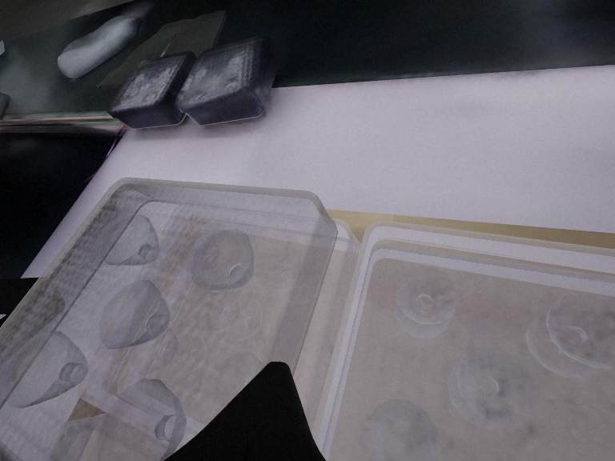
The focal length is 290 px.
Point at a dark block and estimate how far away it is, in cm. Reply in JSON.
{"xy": [211, 92], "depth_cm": 33.8}
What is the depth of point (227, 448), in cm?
3.4
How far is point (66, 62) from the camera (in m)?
0.638
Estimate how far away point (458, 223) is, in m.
0.146
